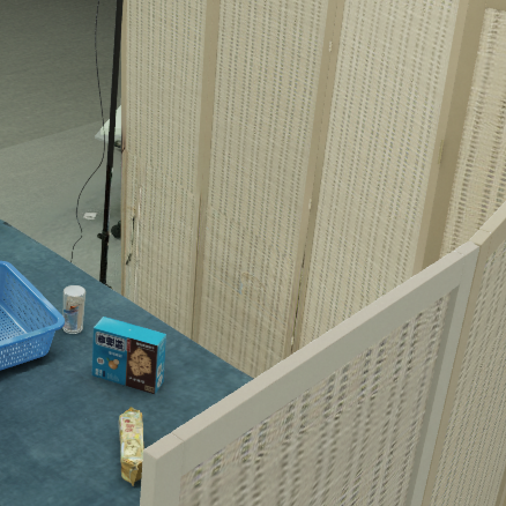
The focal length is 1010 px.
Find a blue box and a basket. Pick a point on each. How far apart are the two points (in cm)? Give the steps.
Blue box: pixel (138, 365), depth ≈ 231.8 cm
Basket: pixel (41, 333), depth ≈ 235.4 cm
Difference across the image ≈ 23.6 cm
Depth difference = 235.4 - 231.8 = 3.6 cm
Total distance = √(difference across the image² + depth difference²) = √(23.6² + 3.6²) = 23.9 cm
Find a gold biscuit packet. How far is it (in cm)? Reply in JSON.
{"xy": [131, 473], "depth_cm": 205.1}
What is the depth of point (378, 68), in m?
2.40
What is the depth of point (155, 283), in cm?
364.3
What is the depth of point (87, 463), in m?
2.12
